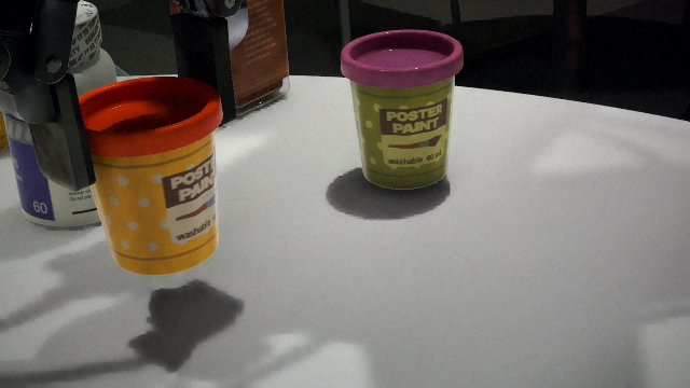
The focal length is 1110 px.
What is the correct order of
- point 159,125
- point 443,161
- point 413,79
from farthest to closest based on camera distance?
point 443,161 → point 413,79 → point 159,125

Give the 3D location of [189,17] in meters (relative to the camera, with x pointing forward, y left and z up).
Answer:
(0.370, 0.052, 0.059)

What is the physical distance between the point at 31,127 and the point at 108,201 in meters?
0.03

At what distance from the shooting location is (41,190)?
44.5 cm

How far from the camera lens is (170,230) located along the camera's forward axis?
361 millimetres

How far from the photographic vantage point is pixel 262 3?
1.772 ft

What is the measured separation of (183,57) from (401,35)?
12.8 centimetres

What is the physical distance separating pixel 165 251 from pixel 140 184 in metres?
0.03

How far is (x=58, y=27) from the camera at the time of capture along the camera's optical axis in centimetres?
31.8

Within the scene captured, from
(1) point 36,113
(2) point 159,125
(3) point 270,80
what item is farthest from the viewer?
(3) point 270,80

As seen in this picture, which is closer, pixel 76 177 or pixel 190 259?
pixel 76 177

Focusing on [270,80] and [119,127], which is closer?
[119,127]

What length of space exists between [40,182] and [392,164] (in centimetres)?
14.3

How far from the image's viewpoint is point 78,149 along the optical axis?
13.32 inches

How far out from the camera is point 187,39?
374 mm

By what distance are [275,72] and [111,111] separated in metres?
0.19

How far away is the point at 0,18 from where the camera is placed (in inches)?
12.95

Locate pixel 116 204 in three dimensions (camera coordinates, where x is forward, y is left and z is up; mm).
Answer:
(357, 74, -3)

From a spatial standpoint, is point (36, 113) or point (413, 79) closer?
point (36, 113)

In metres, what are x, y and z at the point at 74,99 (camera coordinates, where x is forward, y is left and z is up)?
(0.332, 0.081, 0.028)

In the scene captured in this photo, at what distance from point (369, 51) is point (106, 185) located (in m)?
0.16

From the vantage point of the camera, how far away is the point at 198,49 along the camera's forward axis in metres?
0.37

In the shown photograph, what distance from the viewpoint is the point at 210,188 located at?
1.205 ft
